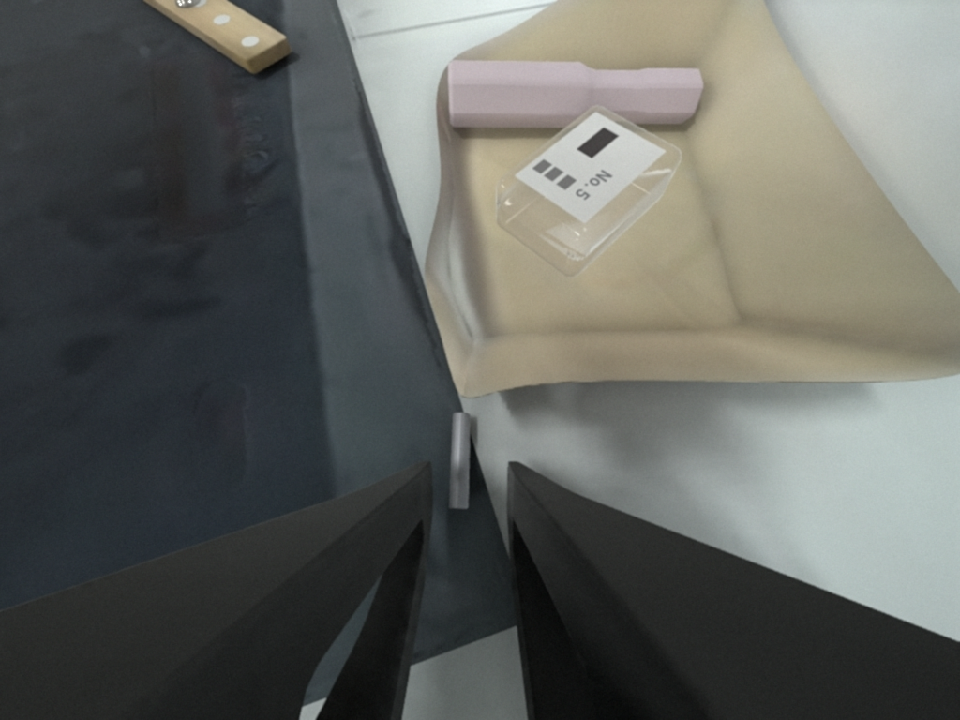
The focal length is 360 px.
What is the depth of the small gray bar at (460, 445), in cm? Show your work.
Physical size: about 2.6 cm
Opposite edges: (458, 508), (462, 412)
Apparent size = sqrt((462 - 458)^2 + (508 - 412)^2) = 96 px
Depth = focal length * physical size / apparent size = 360 * 2.6 / 96 = 9.8 cm
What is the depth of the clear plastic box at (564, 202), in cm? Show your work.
Physical size: about 5.7 cm
Opposite edges: (522, 242), (643, 129)
Apparent size = sqrt((643 - 522)^2 + (242 - 129)^2) = 166 px
Depth = focal length * physical size / apparent size = 360 * 5.7 / 166 = 12.4 cm
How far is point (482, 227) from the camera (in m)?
0.140
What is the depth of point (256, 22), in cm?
17.7
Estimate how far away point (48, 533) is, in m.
0.102
